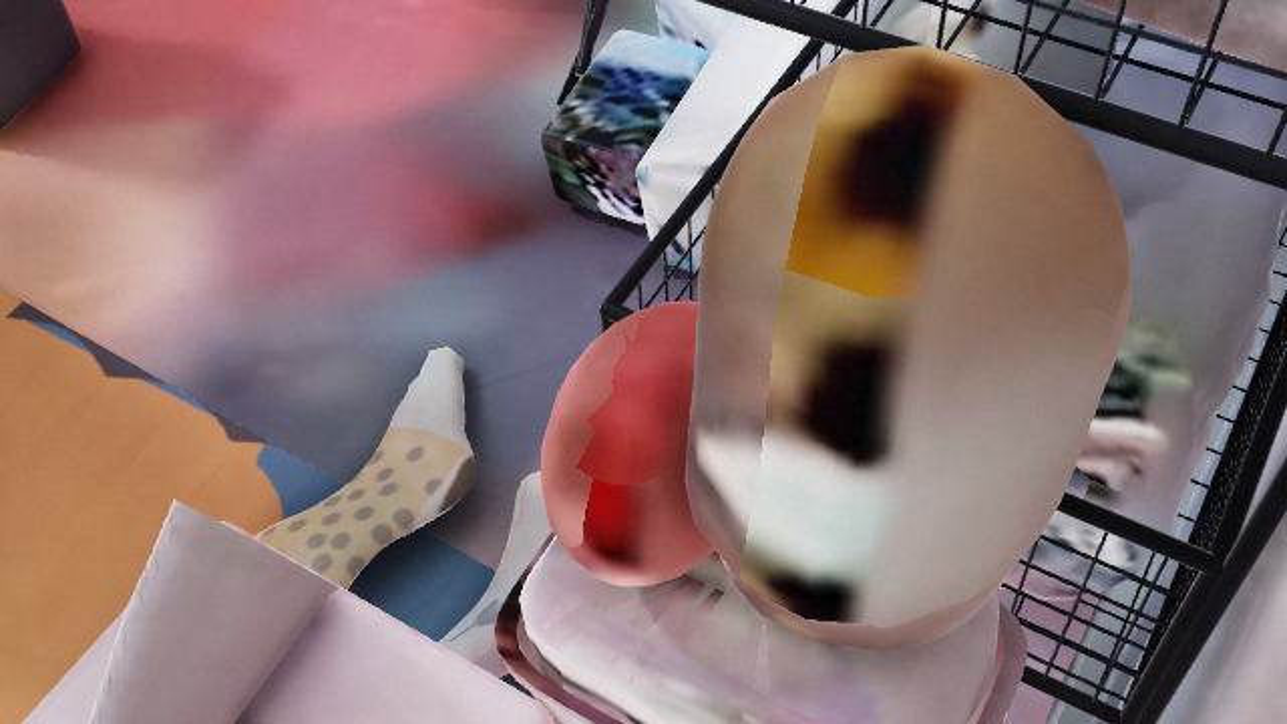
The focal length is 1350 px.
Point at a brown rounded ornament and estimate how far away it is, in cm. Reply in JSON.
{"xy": [887, 196], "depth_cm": 17.0}
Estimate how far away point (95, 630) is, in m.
0.396
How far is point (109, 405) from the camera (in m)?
0.445
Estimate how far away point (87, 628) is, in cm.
39.7
